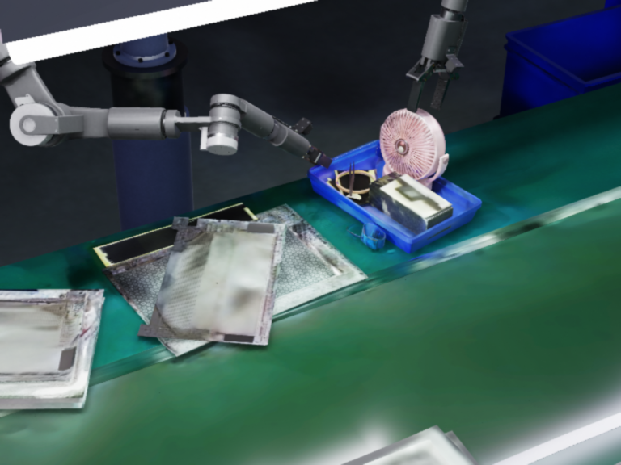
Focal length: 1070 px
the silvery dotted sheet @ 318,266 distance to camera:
2.04m
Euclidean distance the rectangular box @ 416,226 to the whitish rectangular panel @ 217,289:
0.42m
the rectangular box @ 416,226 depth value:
2.10m
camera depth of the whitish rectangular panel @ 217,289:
1.97m
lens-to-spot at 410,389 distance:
1.78m
